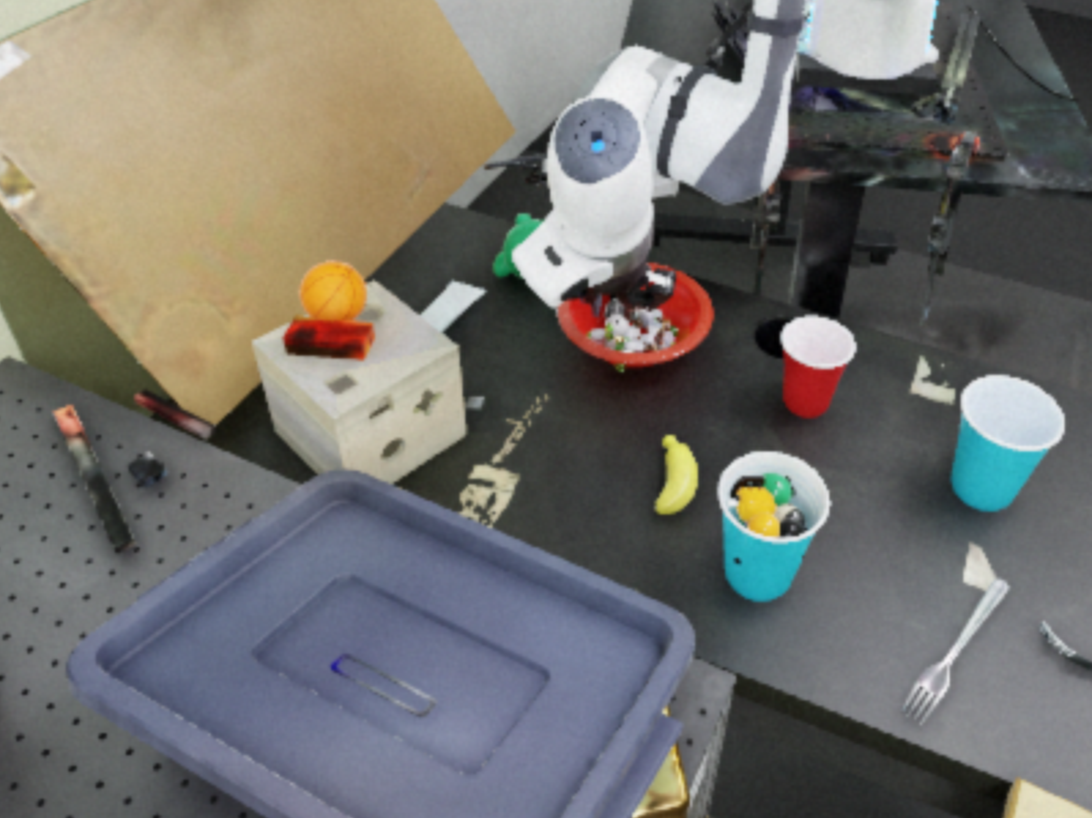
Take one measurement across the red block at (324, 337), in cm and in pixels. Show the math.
True size ≈ 8.0 cm
Edges: (284, 334), (372, 342)
Apparent size = √((372 − 284)² + (342 − 334)²) = 88 px
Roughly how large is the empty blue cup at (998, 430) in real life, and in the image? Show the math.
True size ≈ 12.9 cm
Edges: (955, 489), (1033, 385)
Apparent size = √((1033 − 955)² + (489 − 385)²) = 130 px
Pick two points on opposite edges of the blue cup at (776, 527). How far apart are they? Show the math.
True size ≈ 12.6 cm
Edges: (768, 451), (783, 593)
Apparent size = √((783 − 768)² + (593 − 451)²) = 143 px
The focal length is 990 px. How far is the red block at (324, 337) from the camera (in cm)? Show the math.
Distance from the camera = focal length × true size / apparent size = 990 × 8.0 / 88 = 90.0 cm
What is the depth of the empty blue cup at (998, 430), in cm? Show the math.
Distance from the camera = focal length × true size / apparent size = 990 × 12.9 / 130 = 98.2 cm
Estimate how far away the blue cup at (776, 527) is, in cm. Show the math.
Distance from the camera = focal length × true size / apparent size = 990 × 12.6 / 143 = 87.2 cm
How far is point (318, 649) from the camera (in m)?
0.699
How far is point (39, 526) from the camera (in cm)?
83.2
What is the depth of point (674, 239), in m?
2.571
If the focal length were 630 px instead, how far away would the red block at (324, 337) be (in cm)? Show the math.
Distance from the camera = focal length × true size / apparent size = 630 × 8.0 / 88 = 57.3 cm
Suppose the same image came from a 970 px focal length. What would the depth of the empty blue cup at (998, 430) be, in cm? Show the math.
Distance from the camera = focal length × true size / apparent size = 970 × 12.9 / 130 = 96.3 cm
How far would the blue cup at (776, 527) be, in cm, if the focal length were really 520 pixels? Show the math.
Distance from the camera = focal length × true size / apparent size = 520 × 12.6 / 143 = 45.8 cm
